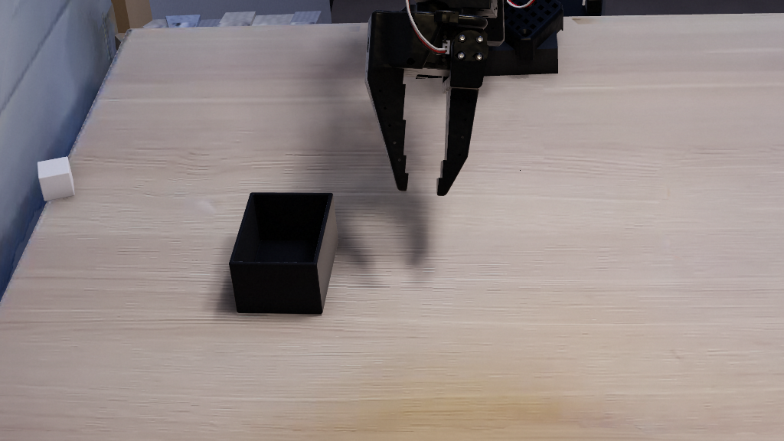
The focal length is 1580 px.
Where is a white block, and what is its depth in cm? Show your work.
Position in the image: (54, 178)
Edge pixels: (51, 159), (59, 198)
Apparent size = √((59 - 51)² + (198 - 159)²) = 40 px
Real size ≈ 2.6 cm
Depth = focal length × real size / apparent size = 1580 × 2.6 / 40 = 102.7 cm
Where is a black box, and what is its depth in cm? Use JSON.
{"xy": [281, 276], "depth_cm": 89.4}
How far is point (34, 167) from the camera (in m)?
1.162
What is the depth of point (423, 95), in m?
1.093
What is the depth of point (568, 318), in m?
0.892
